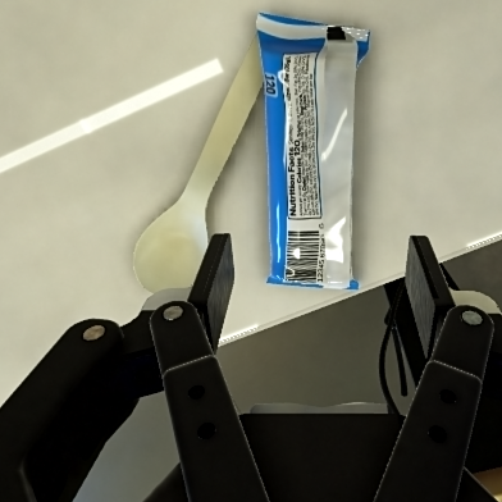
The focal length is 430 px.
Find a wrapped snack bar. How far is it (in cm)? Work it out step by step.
Pixel: (315, 140)
Opposite edges: (301, 286), (313, 22)
Apparent span = √((313 − 301)² + (286 − 22)²) = 264 px
True span ≈ 12.6 cm
Depth = focal length × true span / apparent span = 430 × 12.6 / 264 = 20.5 cm
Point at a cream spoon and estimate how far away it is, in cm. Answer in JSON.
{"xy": [167, 243], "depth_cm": 23.0}
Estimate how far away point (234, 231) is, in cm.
23.1
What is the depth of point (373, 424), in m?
0.088
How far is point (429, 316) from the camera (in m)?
0.125
